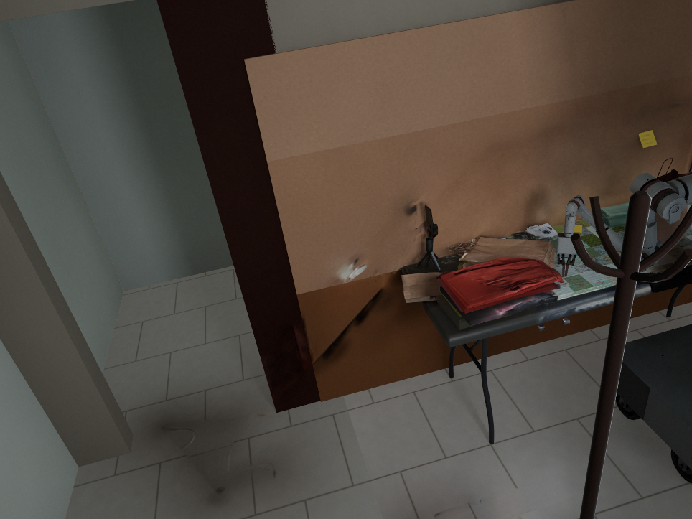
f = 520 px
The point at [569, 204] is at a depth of 7ft.
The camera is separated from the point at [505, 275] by 7ft.
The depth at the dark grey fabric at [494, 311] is 7ft.
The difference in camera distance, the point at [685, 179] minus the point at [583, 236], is -3ft.
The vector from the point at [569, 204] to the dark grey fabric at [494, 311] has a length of 2ft.
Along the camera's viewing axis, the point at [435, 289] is 8ft out.
